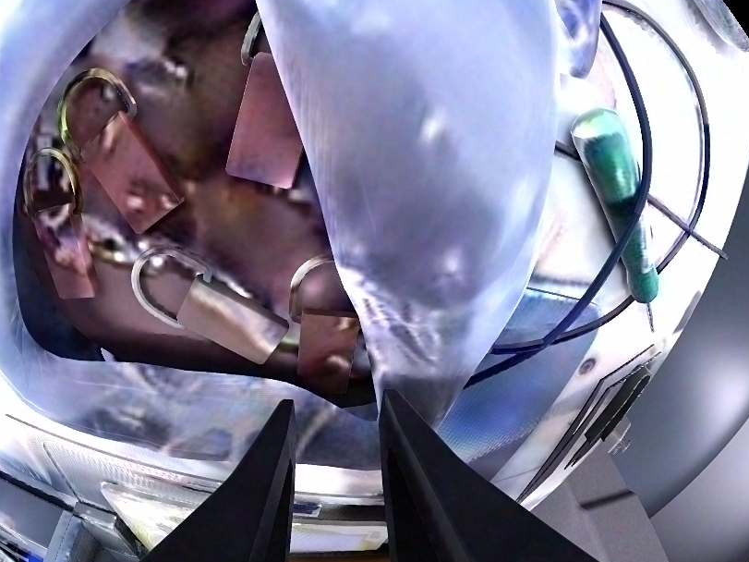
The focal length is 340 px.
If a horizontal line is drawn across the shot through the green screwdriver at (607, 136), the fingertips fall below it.
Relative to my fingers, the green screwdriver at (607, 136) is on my right.
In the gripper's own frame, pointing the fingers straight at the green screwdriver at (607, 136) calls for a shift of 8.1 cm to the right and 7.6 cm up.
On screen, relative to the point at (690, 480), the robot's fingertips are higher.
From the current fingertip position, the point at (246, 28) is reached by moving 2.1 cm to the left, 9.2 cm up and 2.1 cm forward.
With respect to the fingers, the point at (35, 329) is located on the left.
